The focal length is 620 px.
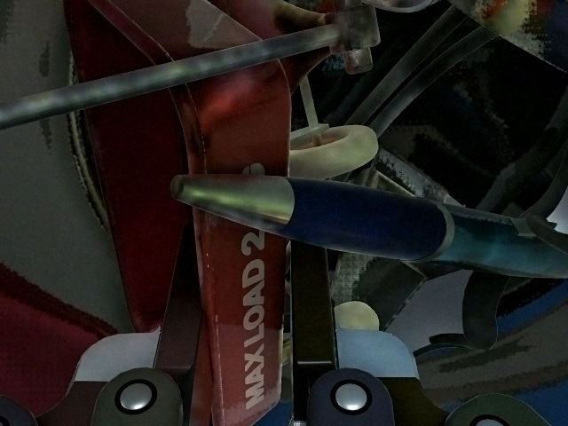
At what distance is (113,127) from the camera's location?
0.12 metres

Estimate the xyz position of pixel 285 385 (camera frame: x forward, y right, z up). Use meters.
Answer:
(0.187, 0.000, -0.052)

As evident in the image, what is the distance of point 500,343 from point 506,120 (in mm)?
71

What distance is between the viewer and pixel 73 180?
15.8 centimetres

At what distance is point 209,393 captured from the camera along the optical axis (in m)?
0.11

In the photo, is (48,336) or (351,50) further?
(48,336)

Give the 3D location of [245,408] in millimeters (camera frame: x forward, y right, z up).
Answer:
(131, -8, -41)

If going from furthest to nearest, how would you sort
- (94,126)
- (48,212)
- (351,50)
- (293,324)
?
(48,212) → (94,126) → (293,324) → (351,50)

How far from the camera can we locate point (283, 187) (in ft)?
0.29

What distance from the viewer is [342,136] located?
0.12 metres

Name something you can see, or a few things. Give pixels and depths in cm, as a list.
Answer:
- blue pen [478,239]: 11.9 cm

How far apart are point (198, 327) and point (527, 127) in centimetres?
10.0

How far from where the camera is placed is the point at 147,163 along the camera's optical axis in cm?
13.4

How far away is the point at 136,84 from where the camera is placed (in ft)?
0.21

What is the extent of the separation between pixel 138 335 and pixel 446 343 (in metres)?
0.08

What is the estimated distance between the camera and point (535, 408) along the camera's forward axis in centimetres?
16.6

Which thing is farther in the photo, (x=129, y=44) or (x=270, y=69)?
(x=129, y=44)

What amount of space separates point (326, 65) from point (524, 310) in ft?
0.32
